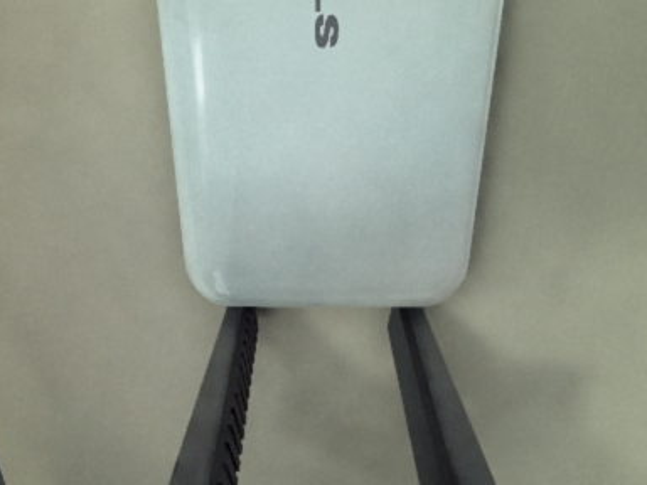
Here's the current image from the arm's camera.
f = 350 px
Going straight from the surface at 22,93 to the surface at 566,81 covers 18.3 centimetres.
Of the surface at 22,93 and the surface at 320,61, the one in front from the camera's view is the surface at 320,61.
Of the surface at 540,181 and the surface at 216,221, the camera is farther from the surface at 540,181.
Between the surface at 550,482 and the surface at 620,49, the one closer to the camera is the surface at 620,49.
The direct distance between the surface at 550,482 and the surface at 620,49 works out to 17.8 centimetres.
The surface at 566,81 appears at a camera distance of 12.1 centimetres.
